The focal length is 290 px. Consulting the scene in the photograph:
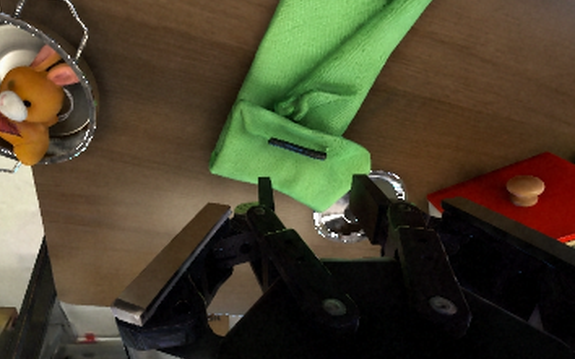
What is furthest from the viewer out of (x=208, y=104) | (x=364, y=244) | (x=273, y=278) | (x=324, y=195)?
(x=364, y=244)

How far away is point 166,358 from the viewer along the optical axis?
6.9 cm

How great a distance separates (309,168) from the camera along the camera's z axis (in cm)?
25.2

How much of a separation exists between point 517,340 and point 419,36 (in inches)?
8.48

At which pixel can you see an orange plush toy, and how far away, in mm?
(21, 121), 170 mm

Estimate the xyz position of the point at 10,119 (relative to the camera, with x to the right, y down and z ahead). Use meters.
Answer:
(-0.186, -0.041, 0.166)

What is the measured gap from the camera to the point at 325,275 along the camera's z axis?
0.081 meters

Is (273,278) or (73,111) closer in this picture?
(273,278)

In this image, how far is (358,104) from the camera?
0.764ft

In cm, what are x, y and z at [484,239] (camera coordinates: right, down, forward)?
(6.7, 2.1, 11.3)

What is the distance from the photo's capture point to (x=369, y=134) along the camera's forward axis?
0.889ft

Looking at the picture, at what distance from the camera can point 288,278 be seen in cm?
8.2

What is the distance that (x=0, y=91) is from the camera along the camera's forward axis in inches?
6.33

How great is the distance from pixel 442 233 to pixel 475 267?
0.061 feet

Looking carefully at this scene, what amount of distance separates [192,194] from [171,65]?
0.386 ft

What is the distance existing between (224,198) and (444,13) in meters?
0.224

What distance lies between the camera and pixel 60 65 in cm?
17.3

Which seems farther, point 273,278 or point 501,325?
point 273,278
